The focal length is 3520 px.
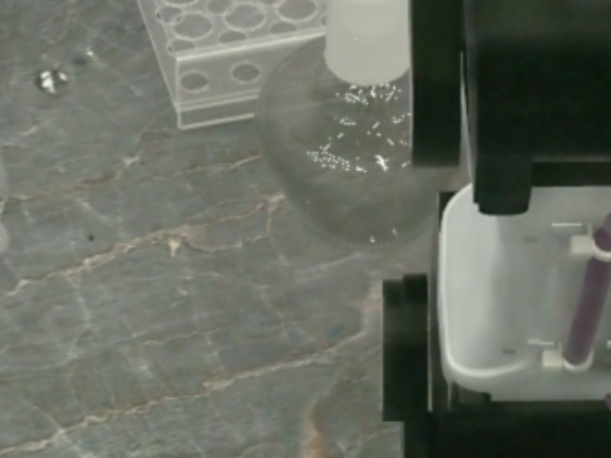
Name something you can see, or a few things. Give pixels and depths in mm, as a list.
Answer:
- clear plastic test tube rack [235, 54]: 1229 mm

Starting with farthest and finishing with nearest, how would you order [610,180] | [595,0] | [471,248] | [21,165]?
1. [21,165]
2. [471,248]
3. [610,180]
4. [595,0]

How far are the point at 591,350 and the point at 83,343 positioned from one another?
0.317 meters

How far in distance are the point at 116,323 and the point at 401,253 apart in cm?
10.2

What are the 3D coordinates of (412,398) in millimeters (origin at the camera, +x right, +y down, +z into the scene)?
(30, 47, 983)

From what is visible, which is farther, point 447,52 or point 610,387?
point 610,387

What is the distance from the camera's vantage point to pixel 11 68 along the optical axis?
4.175ft

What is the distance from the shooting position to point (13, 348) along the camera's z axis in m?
1.172

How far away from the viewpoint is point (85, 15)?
129.3 cm

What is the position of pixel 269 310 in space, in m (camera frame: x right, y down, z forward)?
(-0.012, 0.027, 1.184)

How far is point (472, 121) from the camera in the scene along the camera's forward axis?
0.751 meters

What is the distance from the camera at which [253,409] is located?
115.2cm

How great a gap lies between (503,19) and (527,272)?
138mm

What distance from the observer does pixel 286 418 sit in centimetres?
114.9

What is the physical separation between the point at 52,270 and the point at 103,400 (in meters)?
0.064

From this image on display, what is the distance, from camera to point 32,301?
46.77 inches

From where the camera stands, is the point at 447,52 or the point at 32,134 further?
the point at 32,134

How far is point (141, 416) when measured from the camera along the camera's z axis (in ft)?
3.773
